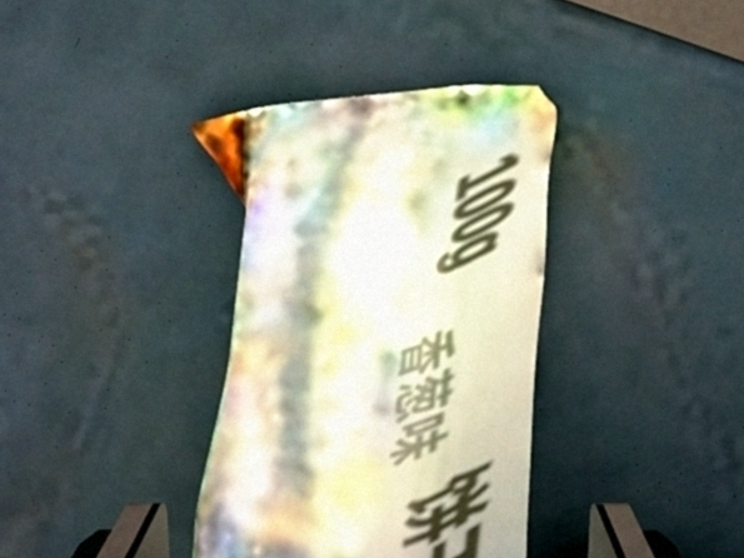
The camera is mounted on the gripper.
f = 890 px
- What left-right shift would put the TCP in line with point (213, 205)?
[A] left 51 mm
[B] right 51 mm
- A
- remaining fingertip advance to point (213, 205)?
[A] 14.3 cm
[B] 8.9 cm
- B
